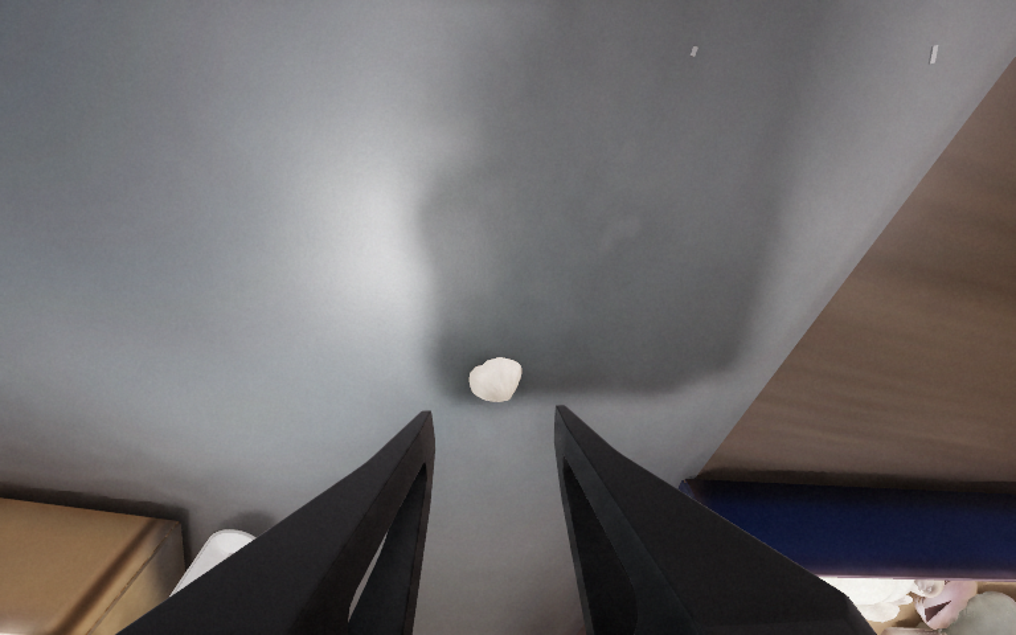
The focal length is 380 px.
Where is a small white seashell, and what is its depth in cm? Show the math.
Pixel: (507, 375)
Edges: (469, 379), (519, 379)
Apparent size = 519 − 469 = 50 px
Physical size ≈ 1.8 cm
Distance = focal length × physical size ÷ apparent size = 380 × 1.8 ÷ 50 = 13.7 cm
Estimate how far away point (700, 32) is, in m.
0.09
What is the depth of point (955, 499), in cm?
17.2
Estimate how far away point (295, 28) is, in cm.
9.0
